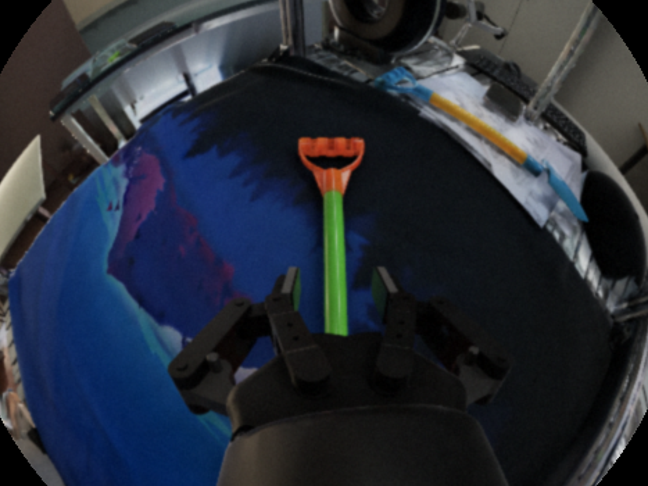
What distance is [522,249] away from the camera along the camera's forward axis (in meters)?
0.247

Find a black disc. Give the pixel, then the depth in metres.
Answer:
(598,193), 0.222 metres

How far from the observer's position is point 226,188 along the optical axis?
0.278 meters

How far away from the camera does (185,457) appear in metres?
0.161

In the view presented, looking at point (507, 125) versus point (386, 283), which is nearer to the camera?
point (386, 283)

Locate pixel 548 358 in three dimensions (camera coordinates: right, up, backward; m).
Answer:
(0.271, -0.138, -0.193)

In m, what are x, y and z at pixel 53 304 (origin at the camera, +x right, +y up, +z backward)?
(-0.413, -0.093, -0.213)

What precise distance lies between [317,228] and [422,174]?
149 mm

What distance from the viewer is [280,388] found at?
72mm

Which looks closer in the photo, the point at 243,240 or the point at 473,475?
the point at 473,475

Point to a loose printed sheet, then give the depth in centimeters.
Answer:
[576,178], 27.0 centimeters

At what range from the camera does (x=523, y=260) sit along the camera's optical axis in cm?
24.2

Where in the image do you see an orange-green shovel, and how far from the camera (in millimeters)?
(336, 265), 213 millimeters

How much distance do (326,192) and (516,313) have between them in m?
0.253

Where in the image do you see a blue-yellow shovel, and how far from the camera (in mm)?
(447, 106), 307 mm

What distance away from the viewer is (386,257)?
24.5cm

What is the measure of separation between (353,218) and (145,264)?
0.804 ft

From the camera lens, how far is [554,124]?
1.201 ft

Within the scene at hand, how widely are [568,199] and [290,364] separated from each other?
1.322 feet

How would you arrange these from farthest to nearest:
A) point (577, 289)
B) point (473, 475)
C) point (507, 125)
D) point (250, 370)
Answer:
1. point (507, 125)
2. point (577, 289)
3. point (250, 370)
4. point (473, 475)

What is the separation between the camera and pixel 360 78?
1.212ft
